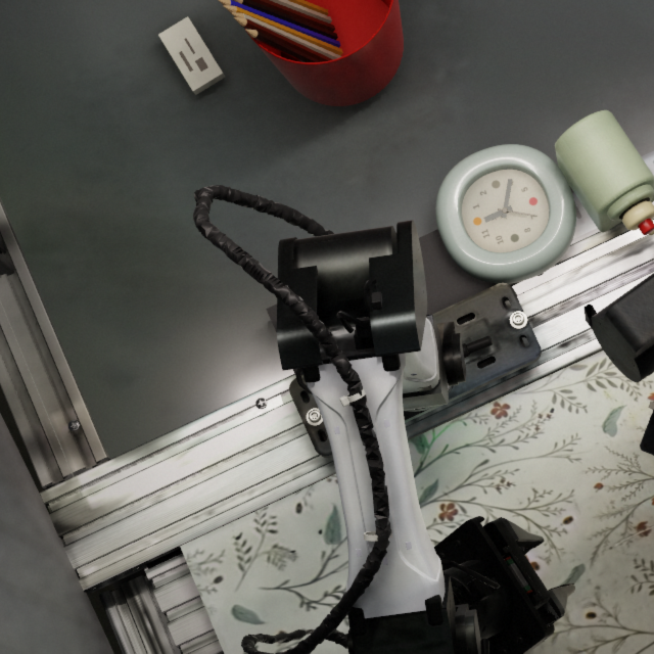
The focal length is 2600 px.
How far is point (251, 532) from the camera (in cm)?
211.6
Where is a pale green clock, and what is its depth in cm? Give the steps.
Position in the image: (517, 195)
Opposite edges: (440, 236), (572, 192)
Size in the image = √((572 - 440)² + (236 - 192)²) = 139 px
Physical size ≈ 11.3 cm
Distance from the camera = focal length · physical size / size in the image = 2600 · 11.3 / 139 = 211.4 cm
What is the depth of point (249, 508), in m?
2.125
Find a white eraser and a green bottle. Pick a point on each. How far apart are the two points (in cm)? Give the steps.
White eraser: pixel (194, 59), depth ≈ 219.3 cm
Green bottle: pixel (586, 167), depth ≈ 206.8 cm
Offset across the image ≈ 33.8 cm
Depth offset = 219.3 - 206.8 = 12.5 cm
Total distance = √(offset across the image² + depth offset²) = √(33.8² + 12.5²) = 36.0 cm
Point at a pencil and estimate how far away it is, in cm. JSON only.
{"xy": [267, 11], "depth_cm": 208.2}
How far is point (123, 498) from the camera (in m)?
2.134
